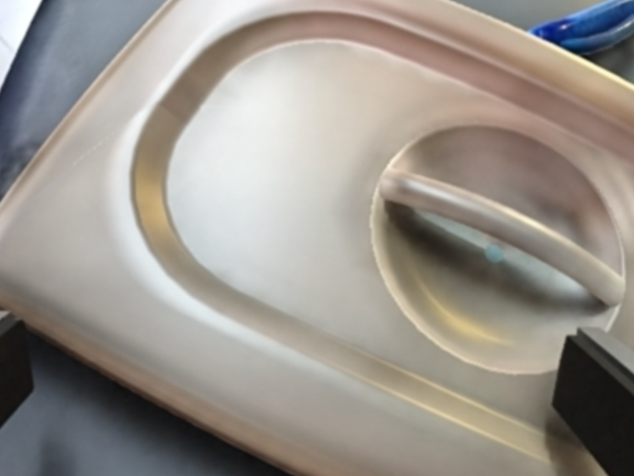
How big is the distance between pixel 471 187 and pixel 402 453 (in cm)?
6.0

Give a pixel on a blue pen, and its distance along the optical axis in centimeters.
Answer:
(587, 32), 13.6 centimeters

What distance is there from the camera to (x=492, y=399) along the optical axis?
88mm

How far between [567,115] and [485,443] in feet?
0.25

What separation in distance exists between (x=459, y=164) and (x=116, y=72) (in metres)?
0.07

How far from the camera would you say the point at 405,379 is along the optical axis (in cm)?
8.7

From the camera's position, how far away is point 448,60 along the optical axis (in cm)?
11.9

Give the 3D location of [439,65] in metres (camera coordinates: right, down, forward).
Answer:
(0.028, -0.039, 0.120)

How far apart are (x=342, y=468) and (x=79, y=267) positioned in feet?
0.18

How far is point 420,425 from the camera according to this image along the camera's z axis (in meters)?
0.08

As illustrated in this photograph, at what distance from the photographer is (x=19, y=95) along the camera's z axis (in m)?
0.12

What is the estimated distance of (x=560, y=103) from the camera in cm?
11.5

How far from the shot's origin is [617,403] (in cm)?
6.2

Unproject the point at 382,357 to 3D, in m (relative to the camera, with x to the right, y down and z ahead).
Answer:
(0.011, 0.020, 0.090)

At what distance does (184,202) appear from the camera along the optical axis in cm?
10.1
